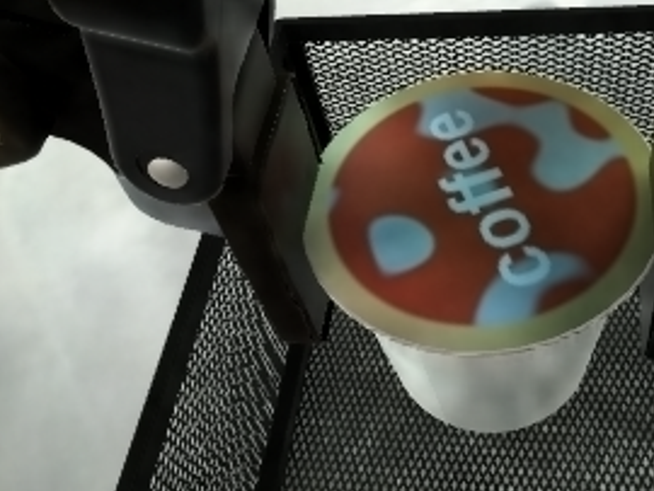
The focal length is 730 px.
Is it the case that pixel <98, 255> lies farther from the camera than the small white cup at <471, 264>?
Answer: yes
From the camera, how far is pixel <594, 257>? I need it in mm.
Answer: 90 millimetres
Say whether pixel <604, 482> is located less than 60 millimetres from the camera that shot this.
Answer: no
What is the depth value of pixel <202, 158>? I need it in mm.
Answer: 75 millimetres
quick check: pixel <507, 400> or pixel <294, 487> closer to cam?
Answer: pixel <507, 400>
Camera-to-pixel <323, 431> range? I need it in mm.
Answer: 162 millimetres
